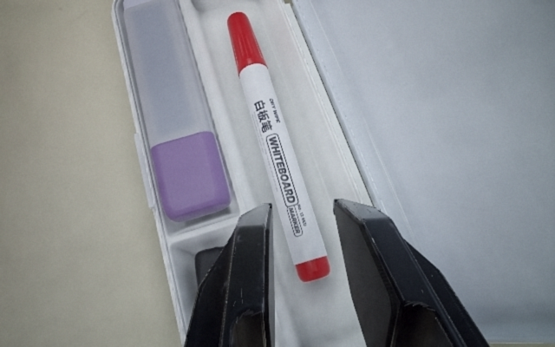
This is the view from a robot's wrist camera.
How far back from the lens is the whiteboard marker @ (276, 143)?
Approximately 141 millimetres

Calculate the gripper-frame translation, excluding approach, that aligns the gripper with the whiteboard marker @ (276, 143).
8 millimetres left / 7 millimetres up

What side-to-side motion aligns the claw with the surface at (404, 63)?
44 millimetres right

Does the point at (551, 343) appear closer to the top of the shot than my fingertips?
No

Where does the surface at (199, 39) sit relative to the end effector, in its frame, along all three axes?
46 millimetres left / 46 millimetres up / 83 millimetres forward

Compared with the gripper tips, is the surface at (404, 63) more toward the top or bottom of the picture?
Top

